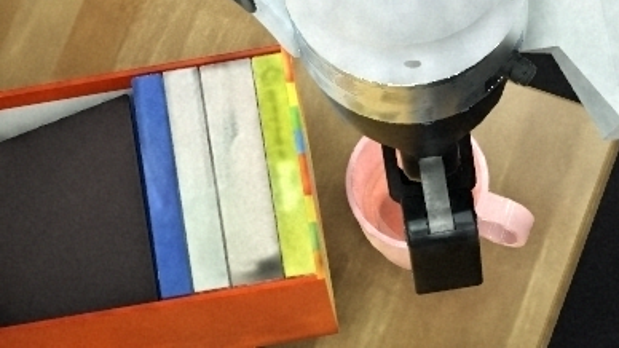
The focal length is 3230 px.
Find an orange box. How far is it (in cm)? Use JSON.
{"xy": [198, 318], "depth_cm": 138.3}
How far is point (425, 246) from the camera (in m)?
1.225
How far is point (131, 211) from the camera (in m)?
1.397
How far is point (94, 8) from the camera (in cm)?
149.9
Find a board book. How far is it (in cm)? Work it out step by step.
Pixel: (219, 90)
Opposite edges: (224, 62), (259, 283)
Apparent span = √((259 - 224)² + (283 - 62)²) = 224 px
Real span ≈ 9.9 cm
Depth = focal length × real span / apparent span = 3230 × 9.9 / 224 = 142.8 cm
